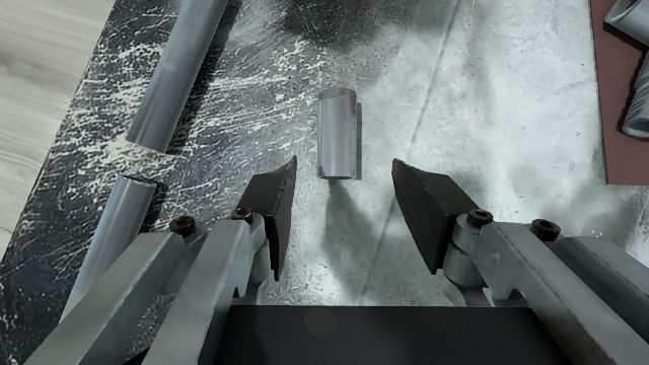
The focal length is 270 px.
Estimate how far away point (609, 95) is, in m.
0.19
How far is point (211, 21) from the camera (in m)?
0.18
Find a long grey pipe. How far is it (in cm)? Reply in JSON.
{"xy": [162, 125], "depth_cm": 16.7}
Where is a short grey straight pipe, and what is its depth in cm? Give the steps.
Position in the image: (334, 104)
Opposite edges: (336, 179), (337, 87)
Size in the image = sqrt((337 - 336)**2 + (179 - 87)**2) = 92 px
Actual size ~ 5.8 cm
Distance = focal length * actual size / size in the image = 270 * 5.8 / 92 = 17.0 cm
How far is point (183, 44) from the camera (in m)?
0.17
